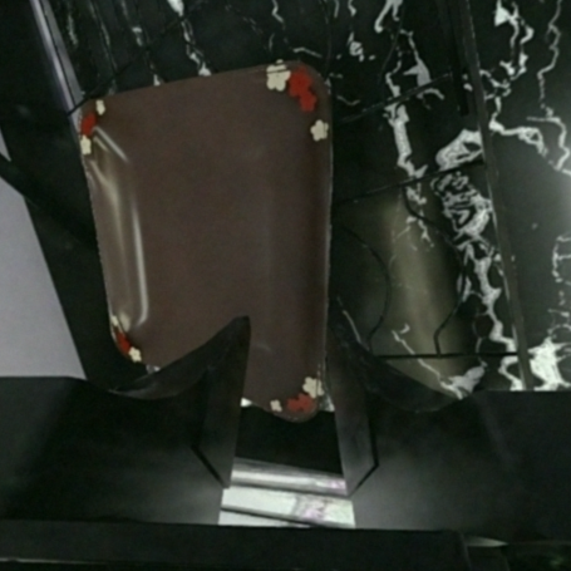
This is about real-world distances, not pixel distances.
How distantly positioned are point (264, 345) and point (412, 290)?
9.5cm

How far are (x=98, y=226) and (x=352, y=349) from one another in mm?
223

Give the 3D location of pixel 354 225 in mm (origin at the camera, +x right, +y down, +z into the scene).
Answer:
(40, -35, 197)

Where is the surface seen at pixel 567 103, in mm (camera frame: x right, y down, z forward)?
(121, -78, 144)

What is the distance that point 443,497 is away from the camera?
44mm

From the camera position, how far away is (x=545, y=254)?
0.529 ft

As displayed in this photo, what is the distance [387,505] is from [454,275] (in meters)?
0.139

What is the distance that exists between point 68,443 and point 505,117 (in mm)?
195

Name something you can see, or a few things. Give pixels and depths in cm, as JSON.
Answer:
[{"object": "dark brown tray", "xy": [229, 176], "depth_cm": 19.8}, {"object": "black rack", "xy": [62, 234], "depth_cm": 26.0}]

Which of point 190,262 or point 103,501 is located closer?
point 103,501

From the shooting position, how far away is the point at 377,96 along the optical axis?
0.175 meters

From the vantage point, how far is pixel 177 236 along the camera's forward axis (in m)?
0.232

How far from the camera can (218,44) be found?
0.205 meters

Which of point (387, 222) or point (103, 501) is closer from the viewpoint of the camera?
point (103, 501)

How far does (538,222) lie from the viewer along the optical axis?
159 millimetres

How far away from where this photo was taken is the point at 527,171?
0.156 m

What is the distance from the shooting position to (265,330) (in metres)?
0.214

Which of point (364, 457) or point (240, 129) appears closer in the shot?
point (364, 457)
